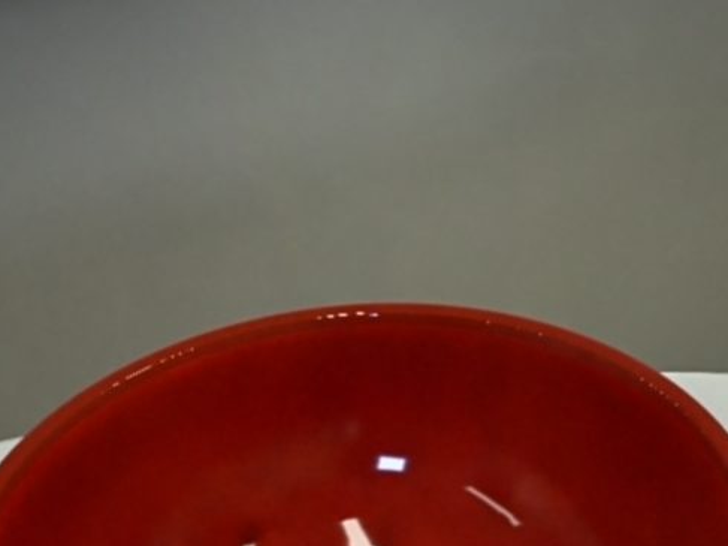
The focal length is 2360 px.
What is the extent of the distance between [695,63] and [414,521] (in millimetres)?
888

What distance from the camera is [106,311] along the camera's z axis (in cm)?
138.2

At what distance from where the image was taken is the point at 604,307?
4.797 ft

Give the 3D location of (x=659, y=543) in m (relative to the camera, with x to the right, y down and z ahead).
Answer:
(0.062, 0.057, 0.491)

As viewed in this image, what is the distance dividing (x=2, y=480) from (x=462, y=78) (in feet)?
2.91

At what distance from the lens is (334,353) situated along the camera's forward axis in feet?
1.72

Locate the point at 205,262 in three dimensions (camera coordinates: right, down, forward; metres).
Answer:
(-0.092, -0.006, 1.378)

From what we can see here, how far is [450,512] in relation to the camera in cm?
52.4

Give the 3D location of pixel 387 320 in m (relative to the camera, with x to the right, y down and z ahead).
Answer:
(0.005, 0.011, 0.520)

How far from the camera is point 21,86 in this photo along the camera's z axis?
1288 mm

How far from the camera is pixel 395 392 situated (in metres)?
0.53

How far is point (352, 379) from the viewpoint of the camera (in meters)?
0.53

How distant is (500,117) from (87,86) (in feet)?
0.79

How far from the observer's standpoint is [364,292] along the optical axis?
1415 millimetres

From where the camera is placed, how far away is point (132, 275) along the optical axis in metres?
1.37
